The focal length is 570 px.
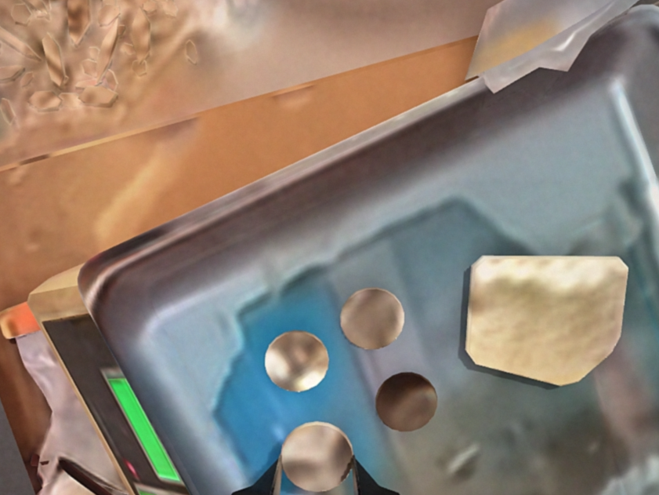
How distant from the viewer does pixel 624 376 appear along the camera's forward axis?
0.235 metres

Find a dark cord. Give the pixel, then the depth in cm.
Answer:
(96, 490), 35.9 cm

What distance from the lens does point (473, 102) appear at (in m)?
0.204

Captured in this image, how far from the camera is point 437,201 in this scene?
0.217m

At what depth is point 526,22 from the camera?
0.204m

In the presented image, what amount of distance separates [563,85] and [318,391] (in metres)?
0.148

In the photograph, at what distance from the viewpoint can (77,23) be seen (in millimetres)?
337

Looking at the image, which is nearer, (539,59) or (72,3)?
(539,59)

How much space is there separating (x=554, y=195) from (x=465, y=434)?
102 mm

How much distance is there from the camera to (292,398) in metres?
0.230

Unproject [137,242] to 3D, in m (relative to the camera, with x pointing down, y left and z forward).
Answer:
(-0.002, 0.069, 0.205)

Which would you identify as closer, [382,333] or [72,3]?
[382,333]

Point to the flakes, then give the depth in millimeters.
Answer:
(139, 49), 341 millimeters

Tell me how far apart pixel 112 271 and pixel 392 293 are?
105 millimetres

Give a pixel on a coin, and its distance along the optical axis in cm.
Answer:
(331, 452), 19.7 cm

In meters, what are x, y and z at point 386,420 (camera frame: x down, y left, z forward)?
(0.069, -0.023, 0.231)

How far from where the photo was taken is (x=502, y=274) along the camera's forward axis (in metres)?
0.215

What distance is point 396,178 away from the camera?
215mm

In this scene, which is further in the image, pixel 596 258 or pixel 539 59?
pixel 596 258

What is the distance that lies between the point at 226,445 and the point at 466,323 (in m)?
0.107
